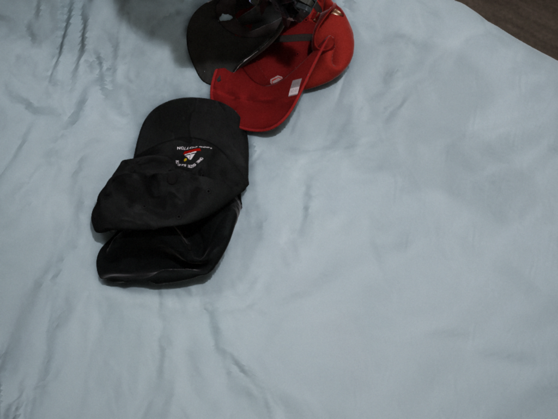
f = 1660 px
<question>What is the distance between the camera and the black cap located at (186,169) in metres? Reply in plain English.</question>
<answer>It's roughly 2.39 m from the lens.</answer>
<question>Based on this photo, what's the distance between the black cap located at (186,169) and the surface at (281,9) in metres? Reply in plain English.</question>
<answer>Around 0.27 m.</answer>
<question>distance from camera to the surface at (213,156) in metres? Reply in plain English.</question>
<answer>I'd say 2.42 m.</answer>
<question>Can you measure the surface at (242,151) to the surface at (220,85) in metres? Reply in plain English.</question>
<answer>It's about 0.11 m.</answer>
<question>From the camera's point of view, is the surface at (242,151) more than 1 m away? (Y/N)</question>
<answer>Y</answer>
